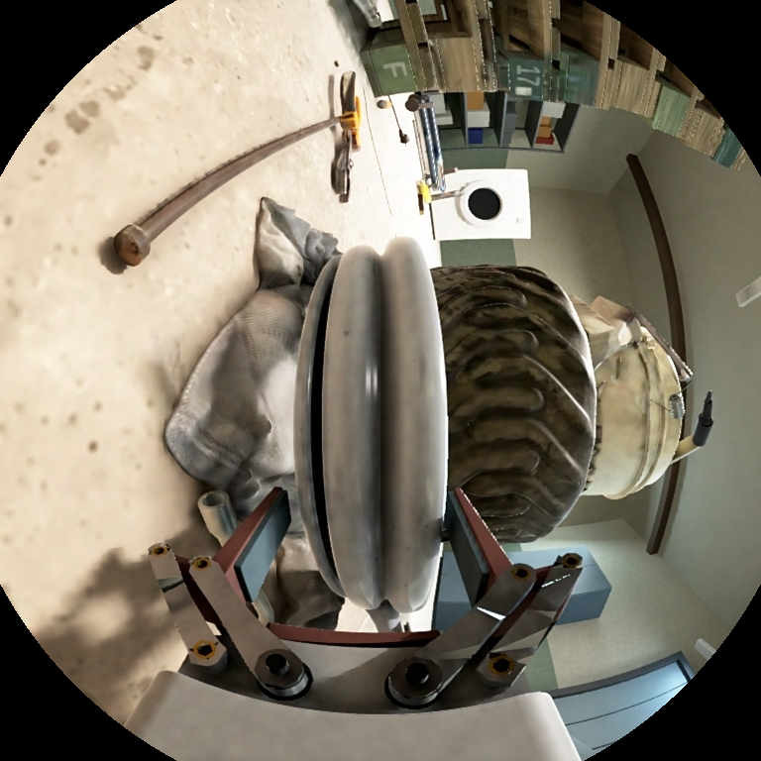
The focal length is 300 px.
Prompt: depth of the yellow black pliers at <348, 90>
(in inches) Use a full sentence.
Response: The yellow black pliers have a depth from the camera of 9.5 inches.

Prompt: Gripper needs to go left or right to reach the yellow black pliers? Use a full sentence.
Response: To reach the yellow black pliers, the hand has to go left.

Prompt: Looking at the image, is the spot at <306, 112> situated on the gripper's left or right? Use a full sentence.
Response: For alignment with the spot at <306, 112>, the direction of travel is left.

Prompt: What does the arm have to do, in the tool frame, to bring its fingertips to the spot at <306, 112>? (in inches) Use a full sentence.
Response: In the end effector's own frame, reaching the spot at <306, 112> takes a move of 2.6 inches to the left, 12.5 inches up and 3.7 inches forward.

